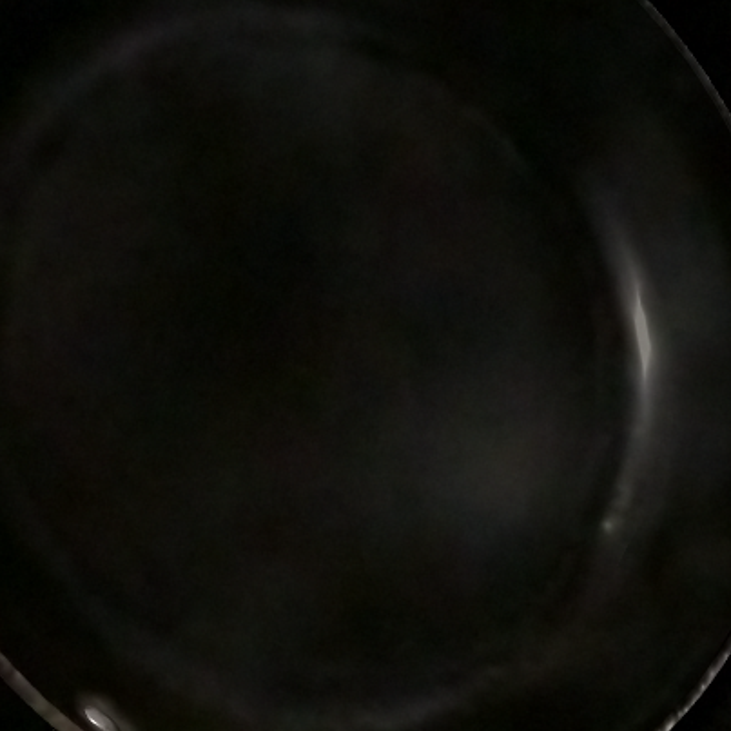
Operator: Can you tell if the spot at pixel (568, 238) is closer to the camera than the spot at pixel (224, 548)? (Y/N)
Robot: N
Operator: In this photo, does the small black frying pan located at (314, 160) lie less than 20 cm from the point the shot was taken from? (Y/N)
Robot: N
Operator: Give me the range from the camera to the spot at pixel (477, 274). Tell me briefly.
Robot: About 33.1 cm.
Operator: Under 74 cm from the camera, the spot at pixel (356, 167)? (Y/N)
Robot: Y
